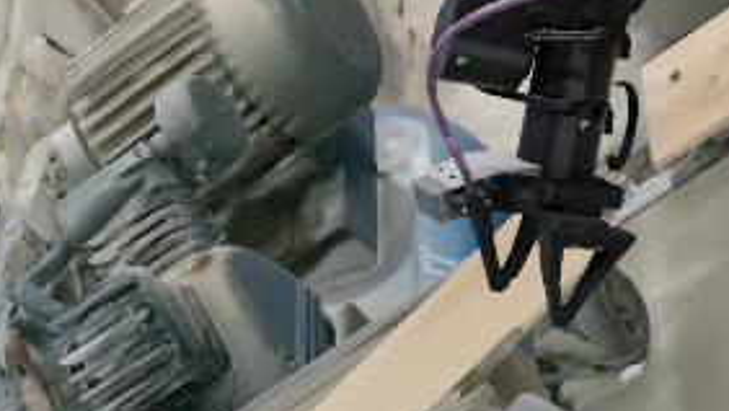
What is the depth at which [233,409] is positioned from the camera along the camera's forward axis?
499.8 centimetres

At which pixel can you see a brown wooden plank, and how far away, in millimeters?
(676, 96), 4156 millimeters

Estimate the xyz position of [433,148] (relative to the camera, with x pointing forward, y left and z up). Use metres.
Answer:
(5.496, -0.071, 0.059)

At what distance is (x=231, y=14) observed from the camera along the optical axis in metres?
5.241

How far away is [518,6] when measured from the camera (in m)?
3.665

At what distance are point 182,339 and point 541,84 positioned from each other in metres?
1.237

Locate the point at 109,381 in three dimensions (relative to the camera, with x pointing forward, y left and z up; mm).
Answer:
(4863, 235, -162)

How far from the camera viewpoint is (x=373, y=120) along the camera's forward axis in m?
5.493

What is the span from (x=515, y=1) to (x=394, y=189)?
186.3cm

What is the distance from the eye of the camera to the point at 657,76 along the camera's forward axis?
4193 millimetres

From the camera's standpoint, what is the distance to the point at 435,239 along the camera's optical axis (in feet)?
17.555

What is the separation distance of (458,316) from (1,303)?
103.8 cm

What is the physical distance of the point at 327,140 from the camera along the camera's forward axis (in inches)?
212.05

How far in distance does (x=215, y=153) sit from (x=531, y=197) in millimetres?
1378

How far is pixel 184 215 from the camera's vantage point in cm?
504.0
